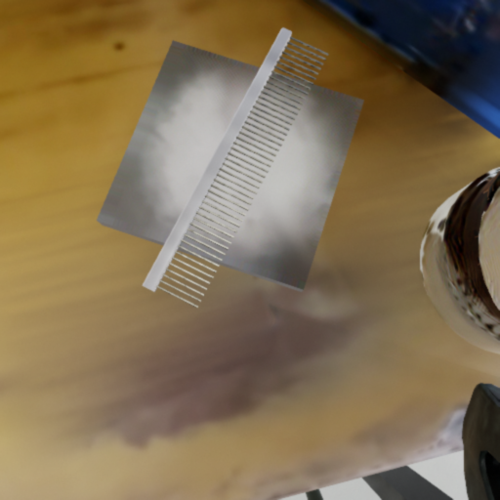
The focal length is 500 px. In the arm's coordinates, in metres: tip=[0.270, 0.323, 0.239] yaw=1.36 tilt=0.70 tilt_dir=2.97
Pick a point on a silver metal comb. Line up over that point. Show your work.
Silver metal comb: at (161, 263)
Going straight down, the gripper lands at: (236, 373)
Error right in the image ≈ -0.035 m
Error up in the image ≈ 0.051 m
Image right, in the arm's axes = (cos(yaw), sin(yaw)) = (cos(1.36), sin(1.36)) = (0.209, 0.978)
Image up, in the arm's axes = (-sin(yaw), cos(yaw)) = (-0.978, 0.209)
Move = error right · image right + error up · image up = -0.035 · (0.209, 0.978) + 0.051 · (-0.978, 0.209) = (-0.057, -0.024) m
Target = tip + move = (0.270, 0.323) + (-0.057, -0.024) = (0.213, 0.299) m
Length of the move = √((-0.057)² + (-0.024)²) = 0.062 m
Lined up before the move (within 0.02 m)? 0.062 ≥ 0.02, so no
